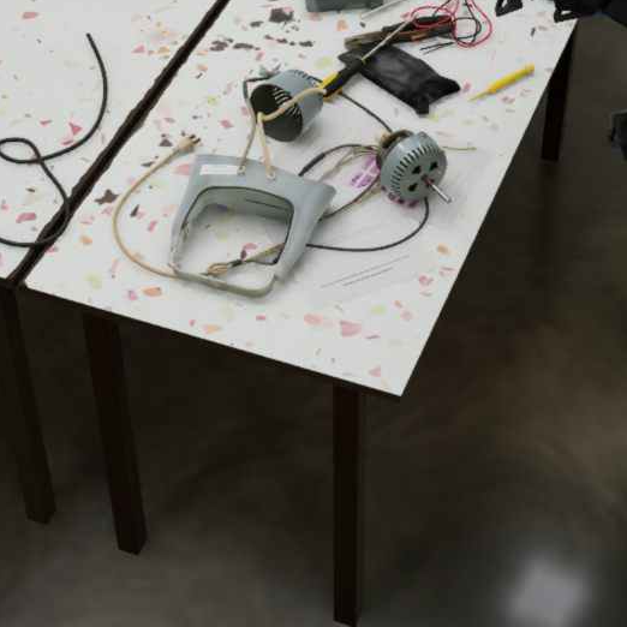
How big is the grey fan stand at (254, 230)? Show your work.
True size: about 19.4 cm
Edge pixels: (179, 206), (303, 247)
Apparent size = sqrt((303 - 179)^2 + (247 - 206)^2) = 131 px
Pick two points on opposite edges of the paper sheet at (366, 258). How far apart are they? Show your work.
True size: about 19.5 cm
Edge pixels: (298, 282), (420, 240)
Apparent size = sqrt((420 - 298)^2 + (282 - 240)^2) = 129 px
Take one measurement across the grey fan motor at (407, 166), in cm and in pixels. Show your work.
True size: about 10.7 cm
Edge pixels: (377, 166), (446, 166)
Apparent size = 446 - 377 = 69 px
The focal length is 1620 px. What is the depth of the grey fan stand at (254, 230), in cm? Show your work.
Distance = focal length * true size / apparent size = 1620 * 19.4 / 131 = 239.9 cm
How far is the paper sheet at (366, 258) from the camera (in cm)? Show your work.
Distance = focal length * true size / apparent size = 1620 * 19.5 / 129 = 244.9 cm
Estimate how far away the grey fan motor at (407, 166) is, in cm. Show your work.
Distance = focal length * true size / apparent size = 1620 * 10.7 / 69 = 251.2 cm
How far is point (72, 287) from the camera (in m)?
2.297
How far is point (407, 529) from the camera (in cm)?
287.7
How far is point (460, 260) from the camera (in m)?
2.326
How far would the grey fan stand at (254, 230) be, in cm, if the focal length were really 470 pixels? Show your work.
Distance = focal length * true size / apparent size = 470 * 19.4 / 131 = 69.6 cm
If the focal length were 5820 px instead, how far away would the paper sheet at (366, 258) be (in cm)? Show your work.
Distance = focal length * true size / apparent size = 5820 * 19.5 / 129 = 879.8 cm
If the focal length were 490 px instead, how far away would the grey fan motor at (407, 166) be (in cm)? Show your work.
Distance = focal length * true size / apparent size = 490 * 10.7 / 69 = 76.0 cm
